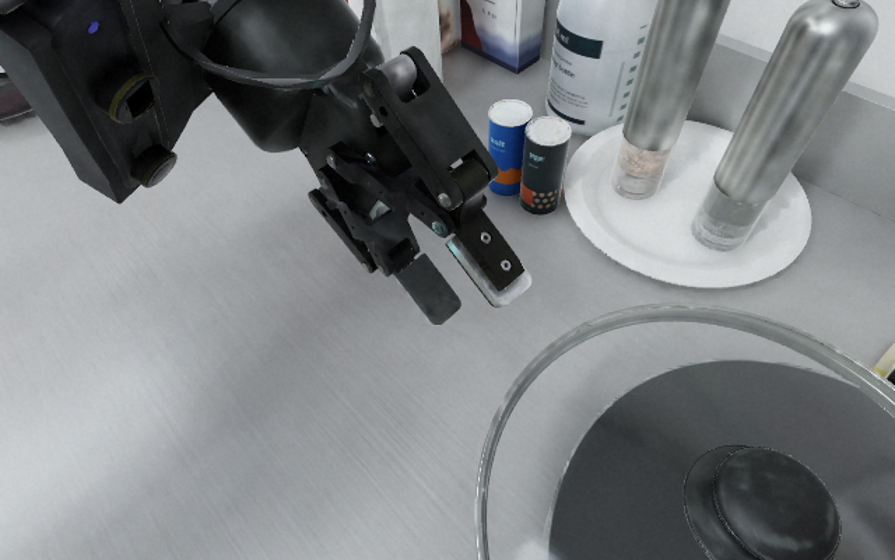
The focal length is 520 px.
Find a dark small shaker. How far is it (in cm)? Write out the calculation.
Pixel: (534, 174)
Endpoints: (534, 214), (550, 116)
Size in the image = √((550 − 534)² + (214 − 116)²) = 99 px
True size ≈ 9.5 cm
Distance = focal length × true size ÷ size in the image = 520 × 9.5 ÷ 99 = 49.9 cm
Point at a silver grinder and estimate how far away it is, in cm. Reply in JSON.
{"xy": [722, 230], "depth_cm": 45.5}
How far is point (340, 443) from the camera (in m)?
0.392
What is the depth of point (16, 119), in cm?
66.3
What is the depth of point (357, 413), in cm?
40.6
